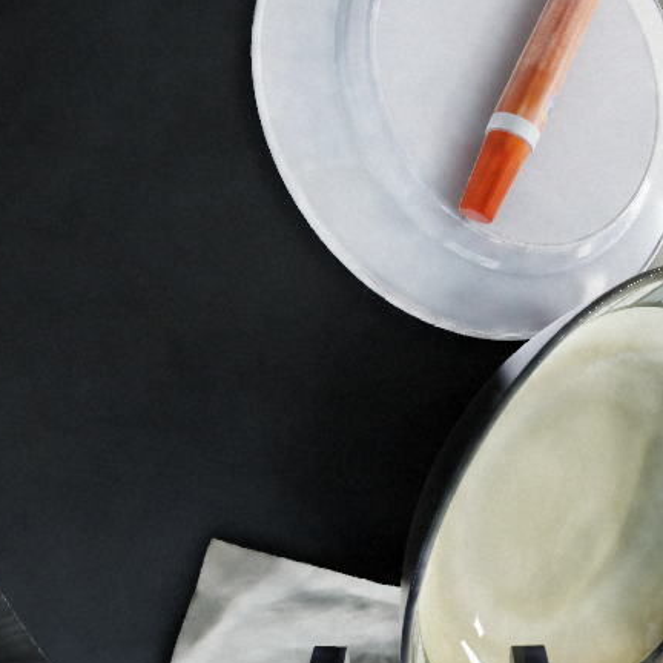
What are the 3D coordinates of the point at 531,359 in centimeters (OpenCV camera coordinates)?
(4.7, 0.6, 13.2)

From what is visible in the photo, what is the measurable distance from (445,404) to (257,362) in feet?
0.221

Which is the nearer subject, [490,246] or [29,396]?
[29,396]

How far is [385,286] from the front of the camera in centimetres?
18.1

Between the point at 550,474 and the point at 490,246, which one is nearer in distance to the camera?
the point at 490,246

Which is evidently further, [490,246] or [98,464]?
[490,246]

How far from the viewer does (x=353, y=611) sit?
0.189 metres

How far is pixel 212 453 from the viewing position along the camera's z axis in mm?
172

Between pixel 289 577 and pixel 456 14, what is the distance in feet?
0.622

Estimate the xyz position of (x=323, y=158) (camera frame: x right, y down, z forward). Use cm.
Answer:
(-0.3, -5.0, 16.7)

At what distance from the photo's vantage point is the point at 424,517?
139 mm

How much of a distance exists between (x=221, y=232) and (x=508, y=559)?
15.6 cm

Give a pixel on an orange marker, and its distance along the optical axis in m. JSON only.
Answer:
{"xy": [514, 112], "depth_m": 0.162}

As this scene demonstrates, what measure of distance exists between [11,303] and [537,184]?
0.544 feet

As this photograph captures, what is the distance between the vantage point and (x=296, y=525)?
18.4cm

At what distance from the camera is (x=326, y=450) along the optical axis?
0.184 meters

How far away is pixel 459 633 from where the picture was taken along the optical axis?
0.621 ft

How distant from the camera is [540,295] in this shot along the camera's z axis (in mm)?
197

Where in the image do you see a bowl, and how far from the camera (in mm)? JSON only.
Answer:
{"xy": [620, 524], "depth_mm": 224}
